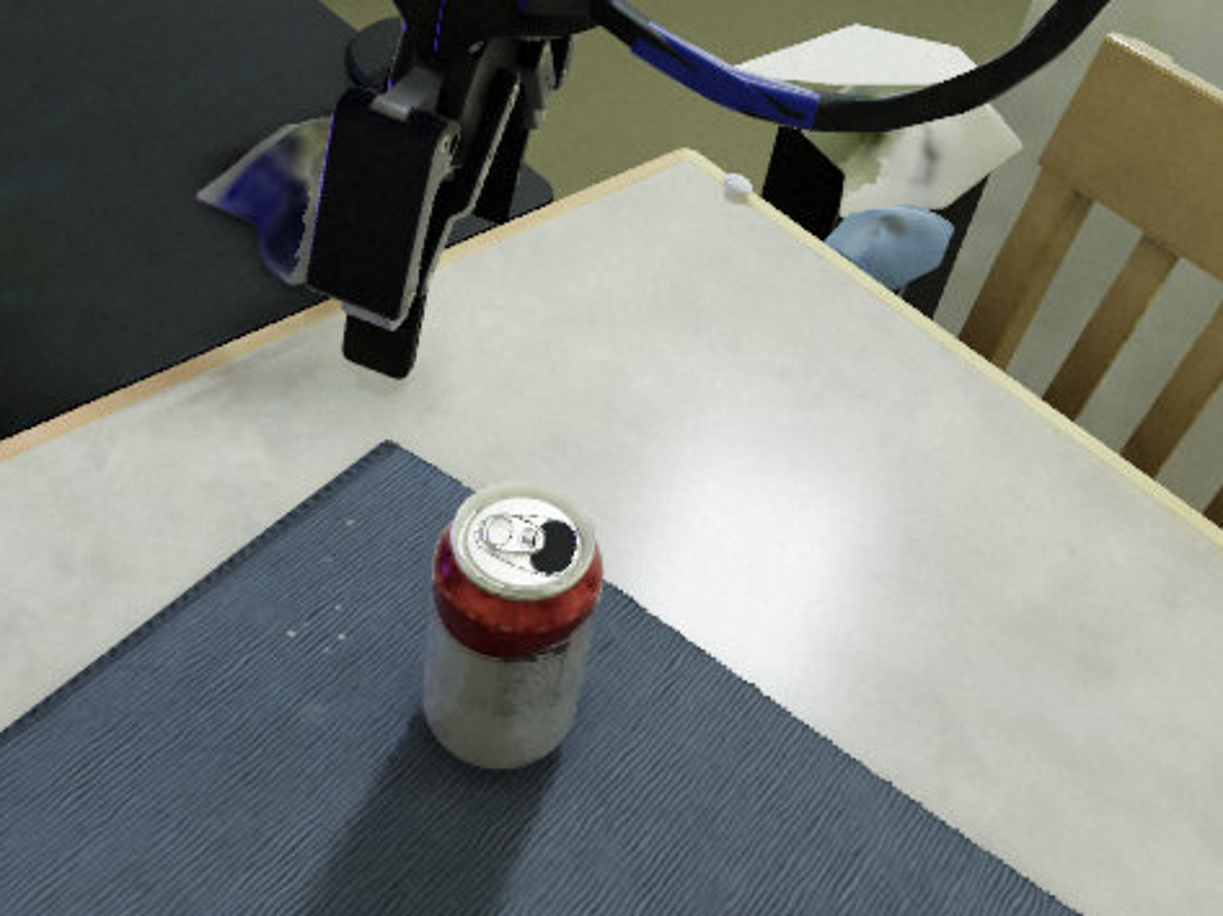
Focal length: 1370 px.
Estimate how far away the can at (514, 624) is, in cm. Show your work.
Physical size ~ 6.0 cm
Edge pixels: (429, 618), (591, 631)
Apparent size = sqrt((591 - 429)**2 + (631 - 618)**2) = 163 px
Distance from the camera = focal length * physical size / apparent size = 1370 * 6.0 / 163 = 50.4 cm
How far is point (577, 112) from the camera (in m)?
2.27
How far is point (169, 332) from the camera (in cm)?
75.8
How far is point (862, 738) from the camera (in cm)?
60.0
